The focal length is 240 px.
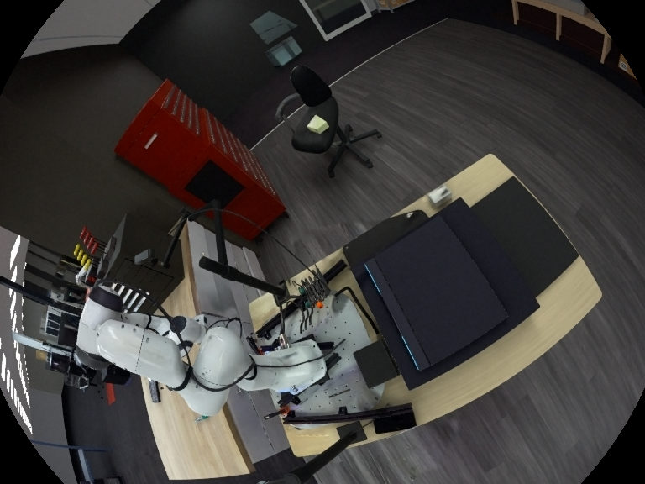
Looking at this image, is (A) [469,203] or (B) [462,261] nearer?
(B) [462,261]

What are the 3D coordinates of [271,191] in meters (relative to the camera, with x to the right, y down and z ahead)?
(-0.443, -0.443, 2.064)

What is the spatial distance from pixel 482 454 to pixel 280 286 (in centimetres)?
154.7

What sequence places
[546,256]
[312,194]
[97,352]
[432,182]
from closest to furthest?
[97,352]
[546,256]
[432,182]
[312,194]

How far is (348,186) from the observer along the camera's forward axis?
2.032m

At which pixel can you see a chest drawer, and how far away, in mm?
[157, 285], 1138 mm

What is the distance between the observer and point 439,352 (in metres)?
0.528

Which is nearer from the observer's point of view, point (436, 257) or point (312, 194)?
point (436, 257)

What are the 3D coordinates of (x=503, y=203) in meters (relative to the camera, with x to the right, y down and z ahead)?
(0.623, -0.131, 0.672)

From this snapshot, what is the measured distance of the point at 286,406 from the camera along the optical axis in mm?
752

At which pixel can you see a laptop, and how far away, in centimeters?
[424, 276], 62.5 centimeters

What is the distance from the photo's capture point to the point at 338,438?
63.3 cm

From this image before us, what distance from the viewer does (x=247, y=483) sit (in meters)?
1.321

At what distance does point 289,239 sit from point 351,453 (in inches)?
69.58

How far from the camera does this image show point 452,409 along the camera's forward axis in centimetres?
52.6

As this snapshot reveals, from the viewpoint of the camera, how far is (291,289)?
955mm

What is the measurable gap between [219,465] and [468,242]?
1.288 m

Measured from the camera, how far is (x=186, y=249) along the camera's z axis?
1309 mm

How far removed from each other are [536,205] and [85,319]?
134.8cm
